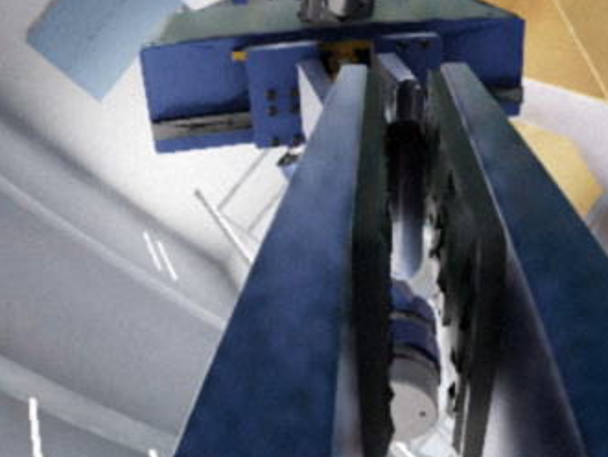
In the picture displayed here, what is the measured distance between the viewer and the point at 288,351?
31 millimetres

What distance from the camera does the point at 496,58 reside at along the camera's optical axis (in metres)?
0.227

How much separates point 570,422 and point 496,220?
0.80 inches

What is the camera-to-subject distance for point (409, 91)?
0.124 meters

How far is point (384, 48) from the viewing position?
0.208 m

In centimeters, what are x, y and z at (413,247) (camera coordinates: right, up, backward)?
(1.8, -0.3, -9.5)

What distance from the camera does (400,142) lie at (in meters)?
0.086

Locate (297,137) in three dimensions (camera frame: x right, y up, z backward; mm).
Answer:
(-3, 34, -219)

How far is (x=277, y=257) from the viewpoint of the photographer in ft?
0.129

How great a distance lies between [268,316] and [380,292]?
0.013 meters

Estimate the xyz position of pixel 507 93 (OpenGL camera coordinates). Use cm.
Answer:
(8.3, 5.6, -23.1)

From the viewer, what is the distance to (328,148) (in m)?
0.056

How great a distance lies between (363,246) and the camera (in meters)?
0.042

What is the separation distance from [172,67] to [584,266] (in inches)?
8.05

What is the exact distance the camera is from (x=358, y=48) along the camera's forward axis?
0.733 feet
